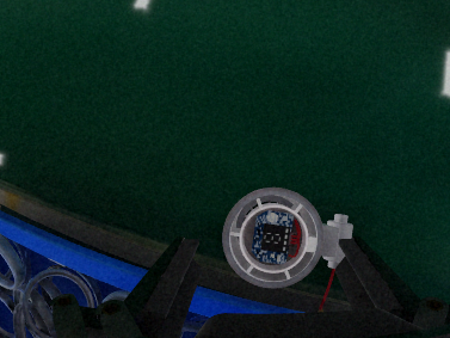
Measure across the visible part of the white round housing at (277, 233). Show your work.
Real span: about 5.4 cm
Edge pixels: (242, 269), (304, 207)
Span in the image = sqrt((304 - 242)^2 + (269 - 207)^2) = 88 px
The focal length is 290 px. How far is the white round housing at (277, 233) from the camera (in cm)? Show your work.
Depth = focal length * real span / span in the image = 290 * 5.4 / 88 = 17.8 cm
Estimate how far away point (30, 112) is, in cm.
21.5
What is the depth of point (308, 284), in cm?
21.9
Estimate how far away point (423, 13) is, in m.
0.210
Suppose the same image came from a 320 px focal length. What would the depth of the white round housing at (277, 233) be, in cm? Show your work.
Depth = focal length * real span / span in the image = 320 * 5.4 / 88 = 19.6 cm
